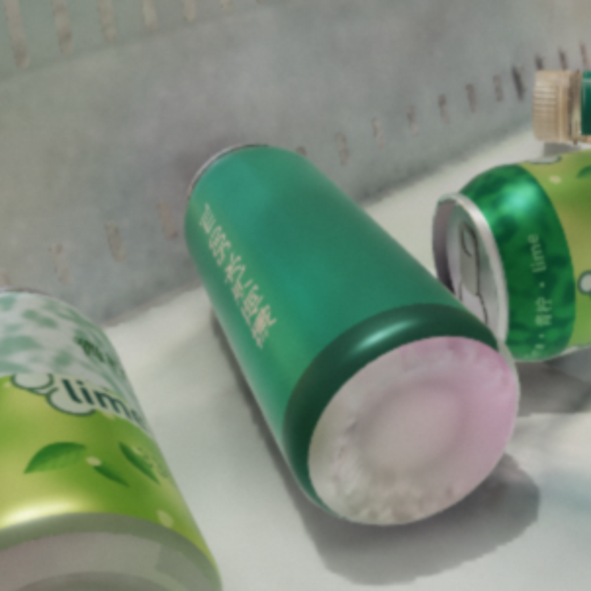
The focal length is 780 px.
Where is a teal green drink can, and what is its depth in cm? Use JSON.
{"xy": [409, 363], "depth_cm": 16.9}
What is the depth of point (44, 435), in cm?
13.9
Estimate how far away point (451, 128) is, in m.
0.431
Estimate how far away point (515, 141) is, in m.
0.455
